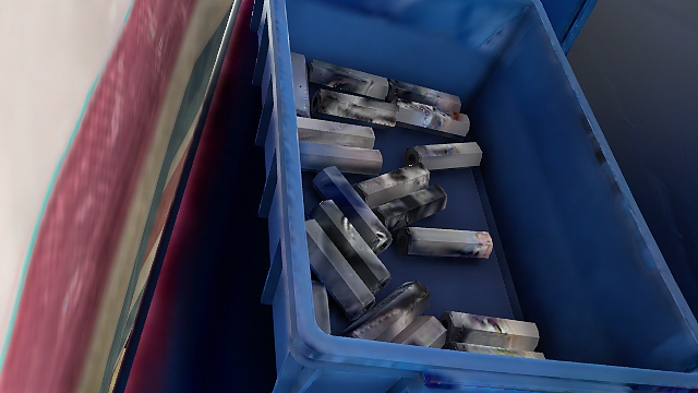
[INFO] distance from the spot at (384, 269) to the hex standoff near (434, 163) (centimeters): 5.4
[INFO] distance from the spot at (21, 197) to the spot at (152, 324) (centimeters): 5.6
[INFO] distance from the spot at (169, 381) to the spot at (227, 250) (centimeters): 4.0
